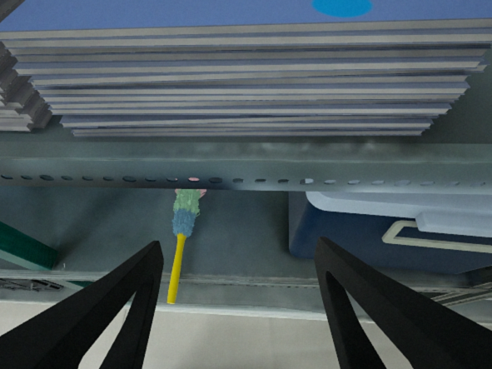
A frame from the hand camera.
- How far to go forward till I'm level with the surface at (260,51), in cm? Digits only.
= 8.3
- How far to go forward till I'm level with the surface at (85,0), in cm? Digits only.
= 11.2
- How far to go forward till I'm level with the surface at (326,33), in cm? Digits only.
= 7.5
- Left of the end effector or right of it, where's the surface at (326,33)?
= right
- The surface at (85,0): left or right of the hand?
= left
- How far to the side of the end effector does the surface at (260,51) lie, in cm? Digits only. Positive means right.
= 1.3
